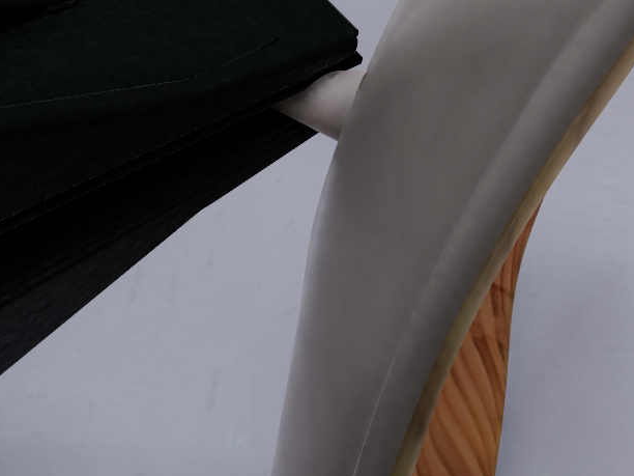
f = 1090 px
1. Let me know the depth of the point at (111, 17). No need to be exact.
14 cm
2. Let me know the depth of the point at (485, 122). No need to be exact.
10 cm
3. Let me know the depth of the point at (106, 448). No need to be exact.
31 cm
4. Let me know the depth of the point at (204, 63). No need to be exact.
14 cm
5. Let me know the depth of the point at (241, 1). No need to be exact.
14 cm
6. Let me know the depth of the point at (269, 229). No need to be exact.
35 cm
